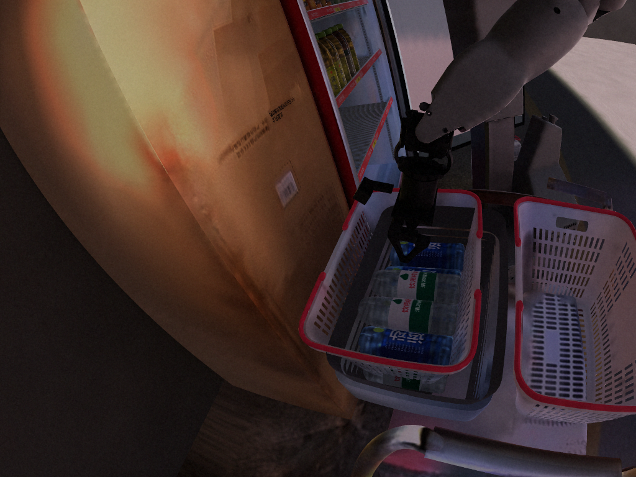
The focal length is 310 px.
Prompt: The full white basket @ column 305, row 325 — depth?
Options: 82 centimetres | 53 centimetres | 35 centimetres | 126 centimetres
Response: 53 centimetres

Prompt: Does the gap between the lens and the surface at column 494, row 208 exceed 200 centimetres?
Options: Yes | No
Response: No

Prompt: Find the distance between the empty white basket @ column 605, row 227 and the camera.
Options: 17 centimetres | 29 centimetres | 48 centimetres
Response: 48 centimetres

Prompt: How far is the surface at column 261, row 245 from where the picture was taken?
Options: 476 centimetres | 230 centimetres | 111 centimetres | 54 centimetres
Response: 54 centimetres

